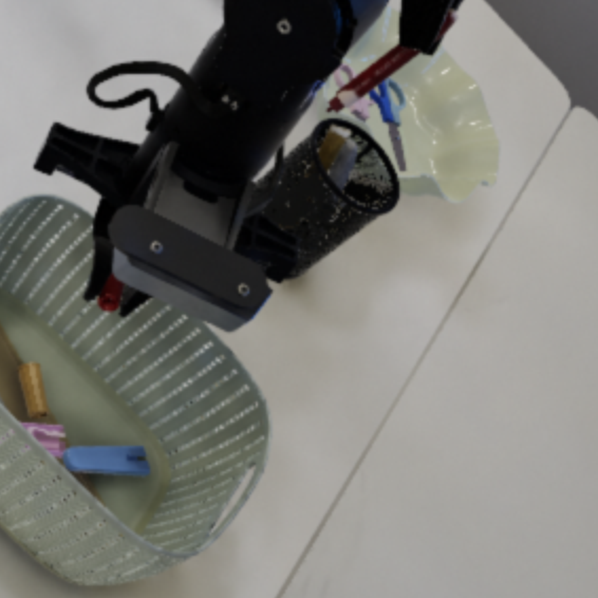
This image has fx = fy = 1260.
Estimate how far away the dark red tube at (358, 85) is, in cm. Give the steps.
True span ≈ 7.2 cm
Edge pixels: (326, 111), (409, 48)
Span in pixels = √((409 − 326)² + (111 − 48)²) = 104 px
Distance = focal length × true span / span in pixels = 1260 × 7.2 / 104 = 87.2 cm
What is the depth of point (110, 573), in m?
0.686
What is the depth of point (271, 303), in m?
0.956
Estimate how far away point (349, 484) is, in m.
0.900
